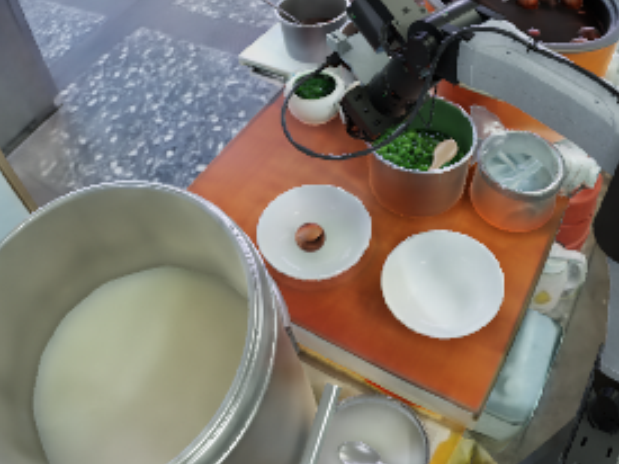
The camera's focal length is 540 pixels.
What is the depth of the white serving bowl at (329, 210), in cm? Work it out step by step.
True size ~ 17.4 cm
Edge pixels: (256, 233), (371, 233)
Size in pixels = 371 - 256 = 115 px
Depth = focal length * true size / size in pixels = 540 * 17.4 / 115 = 81.7 cm
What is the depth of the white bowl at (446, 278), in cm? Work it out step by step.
True size ~ 17.4 cm
Edge pixels: (380, 283), (503, 283)
Size in pixels = 503 - 380 = 123 px
Depth = focal length * true size / size in pixels = 540 * 17.4 / 123 = 76.4 cm
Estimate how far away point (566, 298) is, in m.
1.535
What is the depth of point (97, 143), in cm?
207.2
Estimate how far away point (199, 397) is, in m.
0.608
